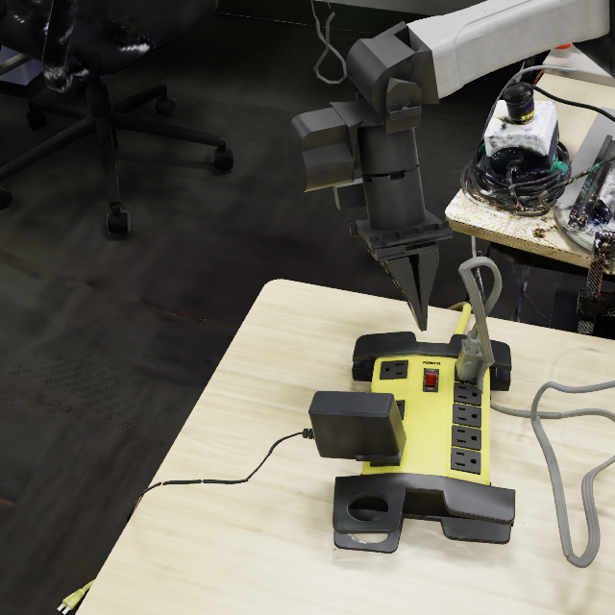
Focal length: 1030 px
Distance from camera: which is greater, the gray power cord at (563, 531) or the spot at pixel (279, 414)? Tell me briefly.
The spot at pixel (279, 414) is more distant.

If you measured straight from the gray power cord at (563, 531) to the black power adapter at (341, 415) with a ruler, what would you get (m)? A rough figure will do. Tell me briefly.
About 0.2 m, straight-line.

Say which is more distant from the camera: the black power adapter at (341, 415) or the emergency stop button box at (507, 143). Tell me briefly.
That's the emergency stop button box.

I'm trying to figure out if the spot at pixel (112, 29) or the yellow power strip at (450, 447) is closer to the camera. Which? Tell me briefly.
Should be the yellow power strip at (450, 447).

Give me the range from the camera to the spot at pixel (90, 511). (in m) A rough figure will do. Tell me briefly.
About 2.0 m.

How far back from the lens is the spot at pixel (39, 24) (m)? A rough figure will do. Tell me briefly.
Estimated at 2.4 m.

